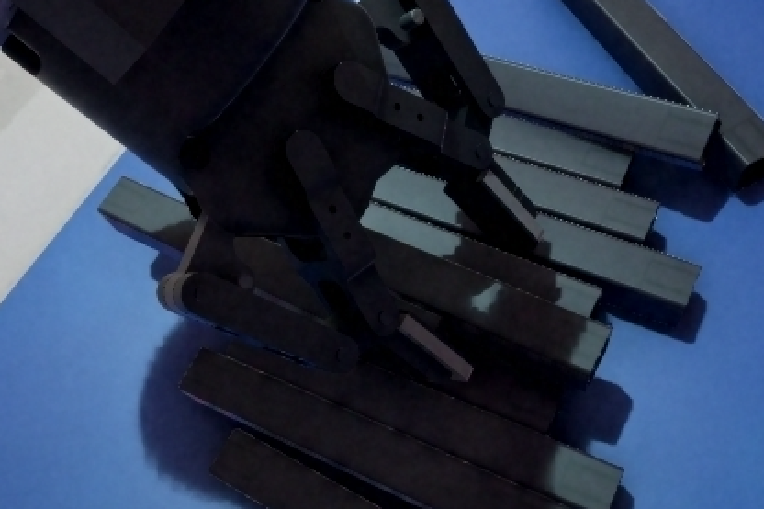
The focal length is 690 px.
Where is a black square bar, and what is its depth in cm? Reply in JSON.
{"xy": [283, 416], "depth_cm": 28.3}
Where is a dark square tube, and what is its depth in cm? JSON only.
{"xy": [467, 311], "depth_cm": 26.3}
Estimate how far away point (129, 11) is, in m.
0.113
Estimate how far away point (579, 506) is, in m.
0.250
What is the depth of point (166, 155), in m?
0.184
